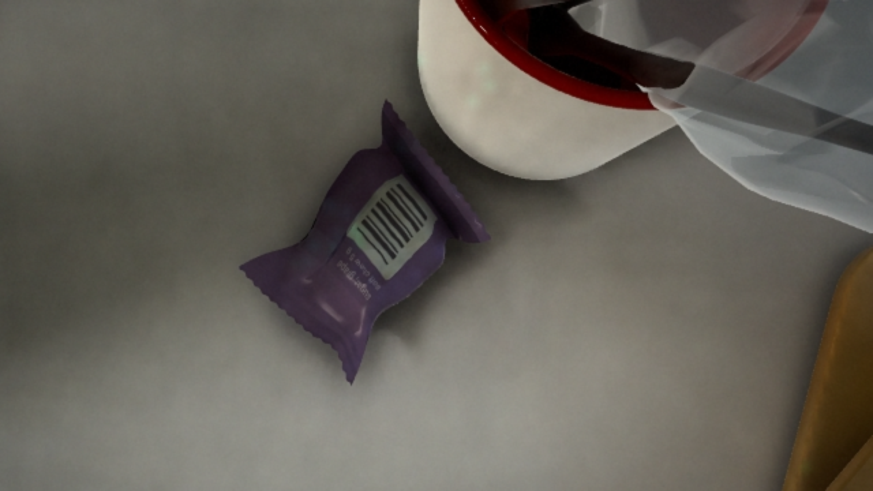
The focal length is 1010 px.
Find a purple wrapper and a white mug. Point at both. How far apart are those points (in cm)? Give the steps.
Purple wrapper: pixel (373, 243), depth ≈ 28.2 cm
White mug: pixel (543, 134), depth ≈ 23.6 cm
Gap in the image plane ≈ 5.0 cm
Depth gap = 28.2 - 23.6 = 4.6 cm
Total distance = √(gap in the image plane² + depth gap²) = √(5.0² + 4.6²) = 6.8 cm
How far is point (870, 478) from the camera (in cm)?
26.0
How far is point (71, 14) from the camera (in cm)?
30.1
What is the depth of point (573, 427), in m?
0.30
